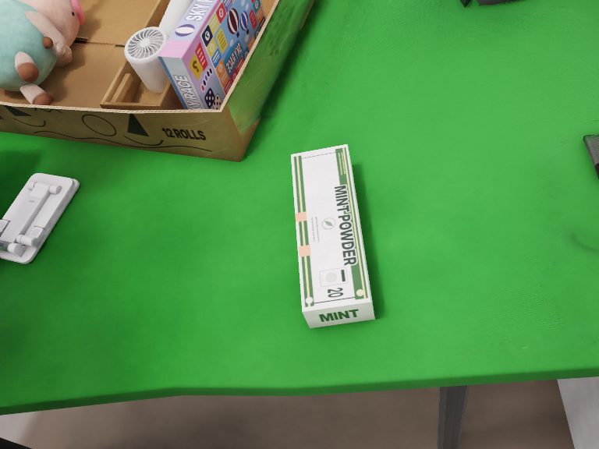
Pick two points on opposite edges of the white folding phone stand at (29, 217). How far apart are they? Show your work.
Physical size ≈ 11.2 cm
Edge pixels: (4, 258), (56, 176)
Apparent size = √((56 − 4)² + (258 − 176)²) = 97 px
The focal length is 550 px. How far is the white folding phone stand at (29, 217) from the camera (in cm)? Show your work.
Depth = focal length × physical size ÷ apparent size = 550 × 11.2 ÷ 97 = 63.5 cm
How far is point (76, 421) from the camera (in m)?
1.352
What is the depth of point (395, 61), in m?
0.663
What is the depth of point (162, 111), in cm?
58.8
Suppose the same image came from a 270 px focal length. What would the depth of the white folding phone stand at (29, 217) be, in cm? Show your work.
Depth = focal length × physical size ÷ apparent size = 270 × 11.2 ÷ 97 = 31.2 cm
